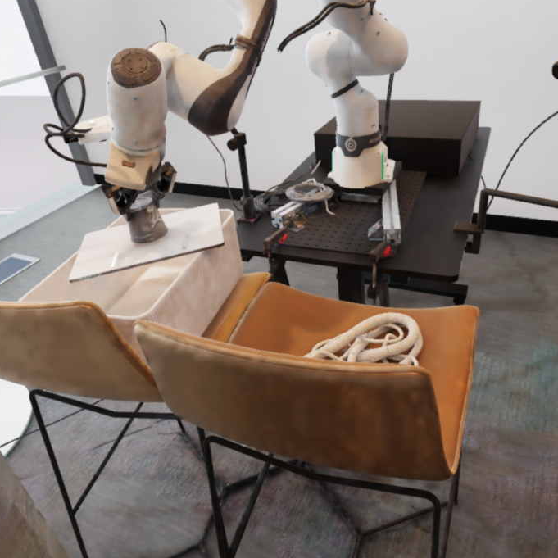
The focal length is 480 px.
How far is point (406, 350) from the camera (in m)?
0.883
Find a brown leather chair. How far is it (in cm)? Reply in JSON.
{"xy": [100, 359], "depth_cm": 69.1}
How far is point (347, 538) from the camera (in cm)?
131.0
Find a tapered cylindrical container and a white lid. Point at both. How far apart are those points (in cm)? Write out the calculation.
Tapered cylindrical container: pixel (146, 218), depth ≈ 94.9 cm
White lid: pixel (193, 232), depth ≈ 97.7 cm
Offset across the image ≈ 9.2 cm
Depth offset = 97.7 - 94.9 = 2.8 cm
Total distance = sqrt(offset across the image^2 + depth offset^2) = sqrt(9.2^2 + 2.8^2) = 9.6 cm
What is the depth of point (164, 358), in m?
0.583
